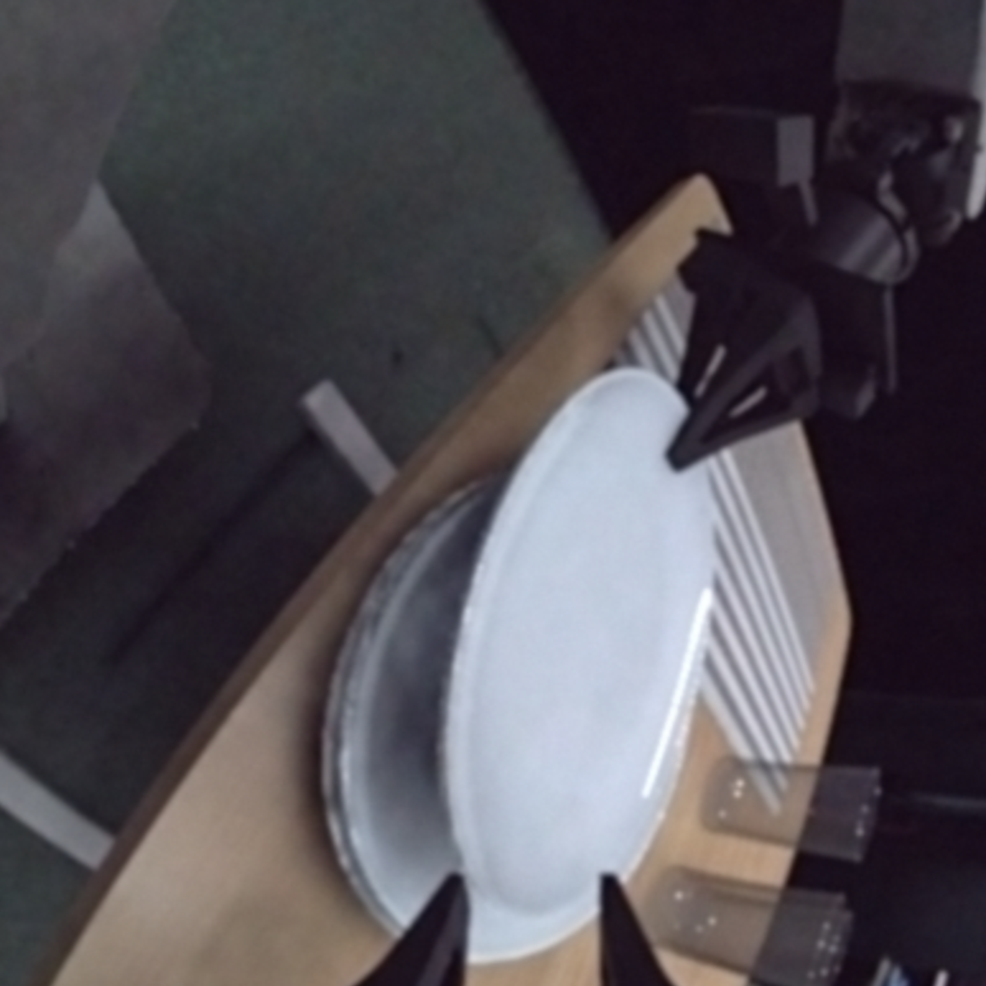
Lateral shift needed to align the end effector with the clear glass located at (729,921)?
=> right: 0.093m
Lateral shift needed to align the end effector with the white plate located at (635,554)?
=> right: 0.033m
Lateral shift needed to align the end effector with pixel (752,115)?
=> right: 0.070m
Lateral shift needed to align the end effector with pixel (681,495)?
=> right: 0.057m
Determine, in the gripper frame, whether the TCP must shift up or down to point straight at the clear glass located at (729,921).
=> down
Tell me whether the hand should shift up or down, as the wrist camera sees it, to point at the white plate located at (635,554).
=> up
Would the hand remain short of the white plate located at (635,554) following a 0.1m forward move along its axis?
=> yes
